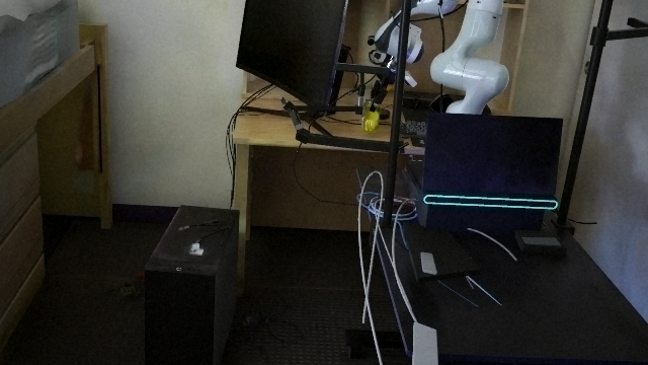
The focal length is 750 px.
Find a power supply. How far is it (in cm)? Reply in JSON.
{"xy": [538, 240], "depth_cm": 210.8}
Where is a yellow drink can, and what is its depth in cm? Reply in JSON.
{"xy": [368, 123], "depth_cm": 286.9}
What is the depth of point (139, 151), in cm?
367.8
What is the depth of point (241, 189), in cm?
301.8
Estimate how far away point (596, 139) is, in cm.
326.1
